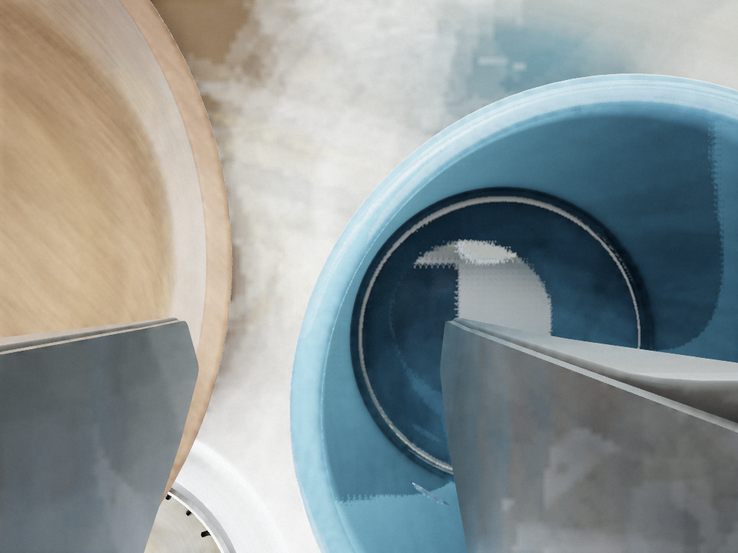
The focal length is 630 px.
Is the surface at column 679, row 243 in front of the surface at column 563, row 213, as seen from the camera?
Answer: Yes.
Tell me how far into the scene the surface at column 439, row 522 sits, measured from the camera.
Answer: The camera is 13.0 cm from the surface at column 439, row 522.
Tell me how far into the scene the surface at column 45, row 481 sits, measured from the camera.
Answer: The camera is 5.7 cm from the surface at column 45, row 481.
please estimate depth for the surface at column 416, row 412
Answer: About 16.3 cm from the camera.
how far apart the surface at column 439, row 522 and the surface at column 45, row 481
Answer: Roughly 9.1 cm.
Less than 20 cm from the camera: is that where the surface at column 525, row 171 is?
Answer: Yes.
